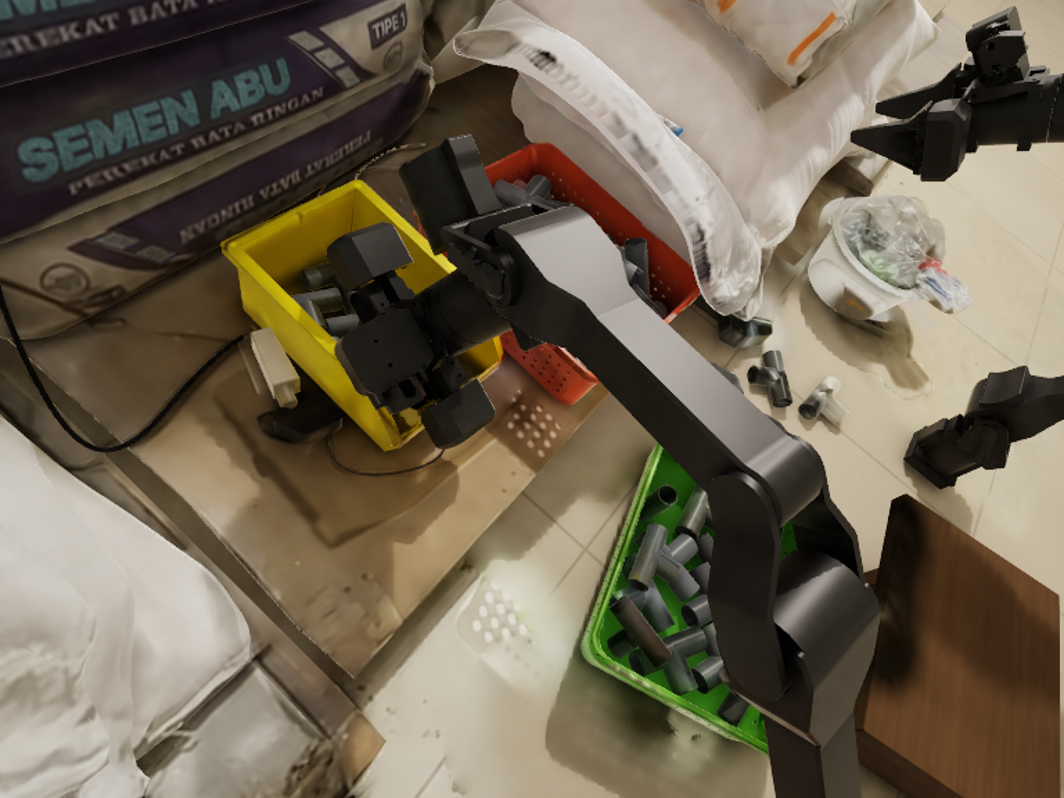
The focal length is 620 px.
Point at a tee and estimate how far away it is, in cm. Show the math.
Pixel: (655, 649)
Edges: (612, 653), (649, 624)
Size in the image = sqrt((649 - 612)^2 + (653 - 624)^2) = 47 px
Real size: about 4.5 cm
Depth = focal length * real size / size in the image = 620 * 4.5 / 47 = 59.4 cm
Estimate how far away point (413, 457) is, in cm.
56.0
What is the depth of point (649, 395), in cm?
32.7
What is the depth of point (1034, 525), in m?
0.855
